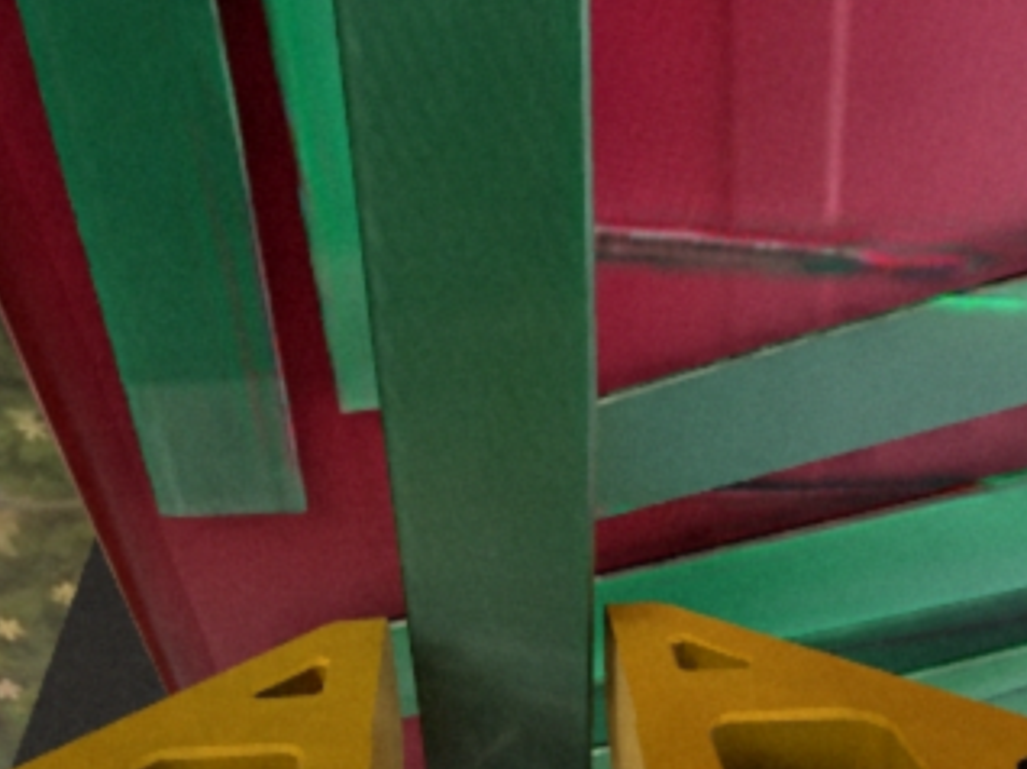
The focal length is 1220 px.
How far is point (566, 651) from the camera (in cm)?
8.9
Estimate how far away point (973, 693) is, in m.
0.14
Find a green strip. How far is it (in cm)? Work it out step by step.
Pixel: (447, 243)
Edge pixels: (358, 232), (593, 227)
Apparent span = √((593 - 358)² + (232 - 227)²) = 235 px
True span ≈ 1.5 cm
Distance from the camera = focal length × true span / apparent span = 1220 × 1.5 / 235 = 7.8 cm
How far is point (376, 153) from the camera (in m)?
0.07
